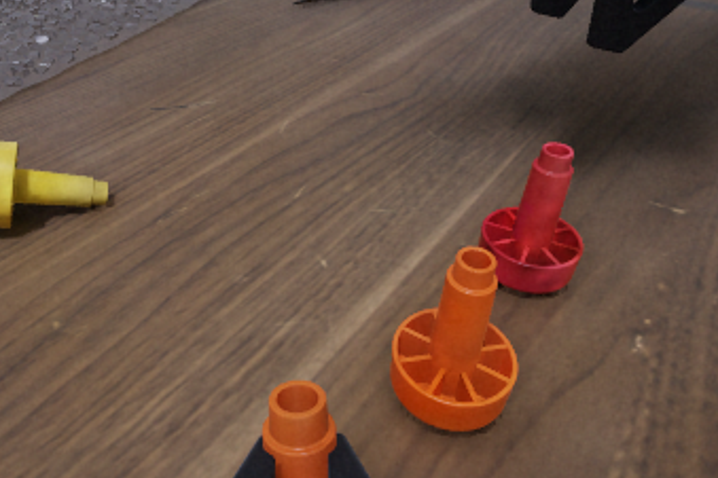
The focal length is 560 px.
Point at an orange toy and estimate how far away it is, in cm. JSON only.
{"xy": [450, 383], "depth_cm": 15.3}
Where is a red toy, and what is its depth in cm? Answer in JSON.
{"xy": [543, 246], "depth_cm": 19.0}
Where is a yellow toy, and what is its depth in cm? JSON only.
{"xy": [3, 187], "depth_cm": 20.5}
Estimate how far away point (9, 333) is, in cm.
18.1
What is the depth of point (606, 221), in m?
0.227
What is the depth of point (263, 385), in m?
0.165
